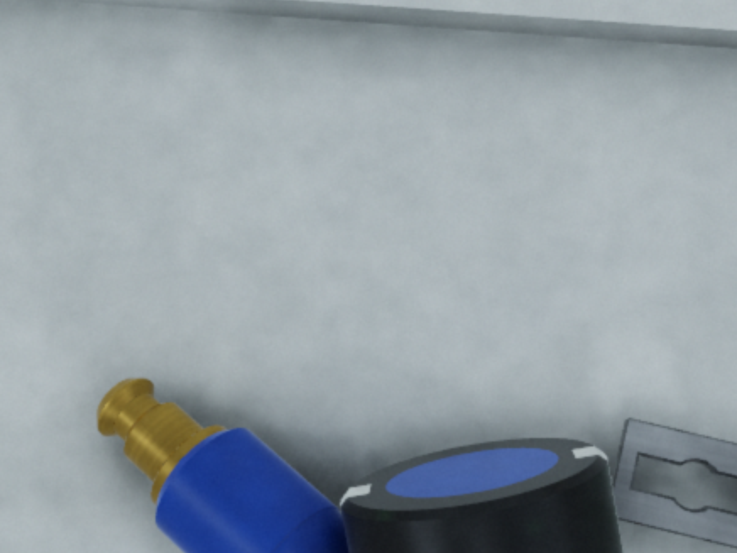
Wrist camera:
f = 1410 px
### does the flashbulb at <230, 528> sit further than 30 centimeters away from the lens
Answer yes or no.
No

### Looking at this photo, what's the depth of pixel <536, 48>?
Approximately 20.8 centimeters.

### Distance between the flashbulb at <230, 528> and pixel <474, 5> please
Straight line: 8.0 centimeters.

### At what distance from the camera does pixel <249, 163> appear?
It's roughly 20.9 centimeters from the lens.

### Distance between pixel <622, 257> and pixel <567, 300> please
Looks like 1.0 centimeters.

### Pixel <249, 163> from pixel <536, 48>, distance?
roughly 4.6 centimeters

